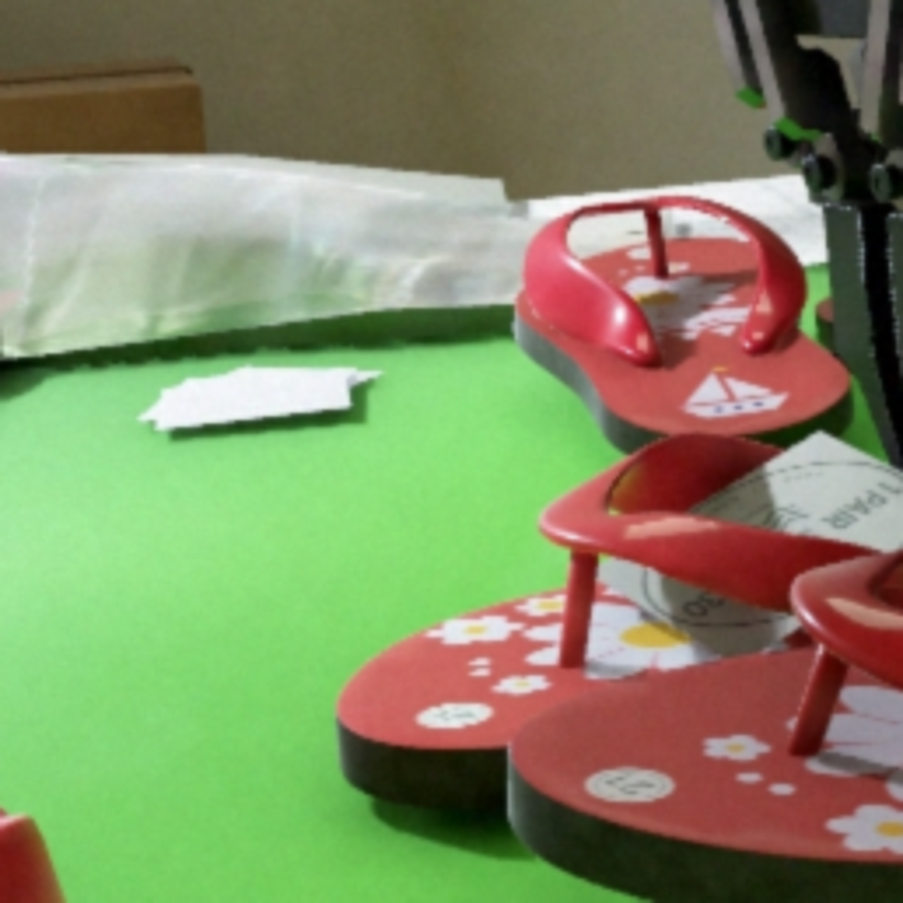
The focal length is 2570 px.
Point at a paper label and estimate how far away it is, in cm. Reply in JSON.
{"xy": [183, 407], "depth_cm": 68.2}
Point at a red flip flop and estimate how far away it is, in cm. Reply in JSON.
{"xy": [817, 775], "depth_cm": 32.5}
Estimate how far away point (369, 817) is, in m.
0.382
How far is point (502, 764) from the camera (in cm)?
37.0
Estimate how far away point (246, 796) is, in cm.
39.4
